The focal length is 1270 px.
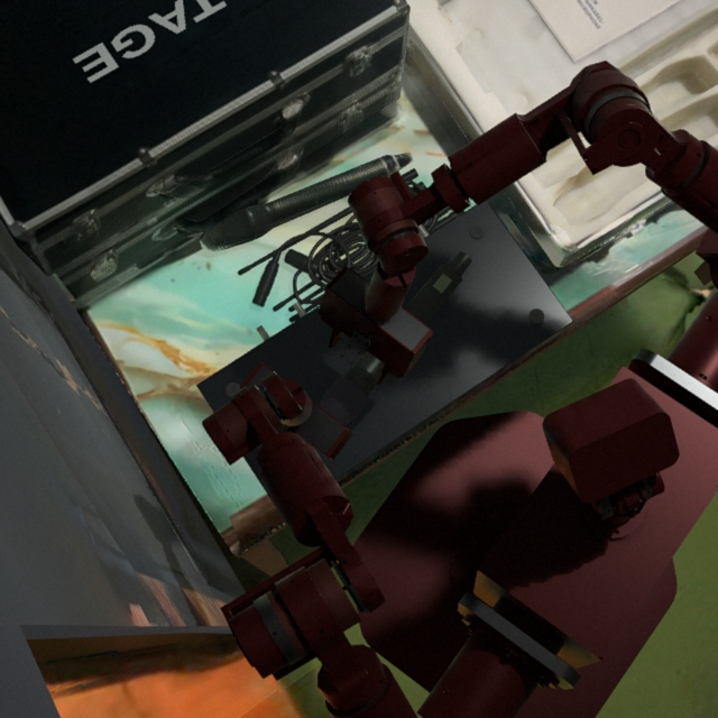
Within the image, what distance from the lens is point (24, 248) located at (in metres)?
1.58

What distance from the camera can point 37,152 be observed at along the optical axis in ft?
5.22

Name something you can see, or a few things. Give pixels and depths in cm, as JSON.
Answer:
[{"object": "open silver edged case", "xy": [524, 209], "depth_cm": 186.0}, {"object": "long black cylinder", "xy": [341, 186], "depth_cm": 187.3}, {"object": "coiled cables", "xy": [292, 257], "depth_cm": 185.6}, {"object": "closed black case", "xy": [220, 202], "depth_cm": 184.0}]

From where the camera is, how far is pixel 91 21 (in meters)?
1.63

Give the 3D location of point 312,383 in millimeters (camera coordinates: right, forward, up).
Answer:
(-66, 1797, -34)

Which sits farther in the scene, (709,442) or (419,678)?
(419,678)

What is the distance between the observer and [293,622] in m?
1.18

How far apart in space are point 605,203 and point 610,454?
744 millimetres

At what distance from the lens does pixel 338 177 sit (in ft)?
6.16

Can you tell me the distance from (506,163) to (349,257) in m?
0.47

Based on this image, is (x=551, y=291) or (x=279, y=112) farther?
(x=551, y=291)

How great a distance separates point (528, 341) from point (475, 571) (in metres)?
0.77

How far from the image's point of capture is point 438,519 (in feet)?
8.12

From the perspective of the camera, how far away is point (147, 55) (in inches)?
63.76

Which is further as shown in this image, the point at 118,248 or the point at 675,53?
the point at 675,53

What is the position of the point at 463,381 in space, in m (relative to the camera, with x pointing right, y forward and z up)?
(0.149, 1.799, -0.033)

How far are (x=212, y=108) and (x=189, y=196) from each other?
0.13 meters

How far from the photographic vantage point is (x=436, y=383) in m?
1.80
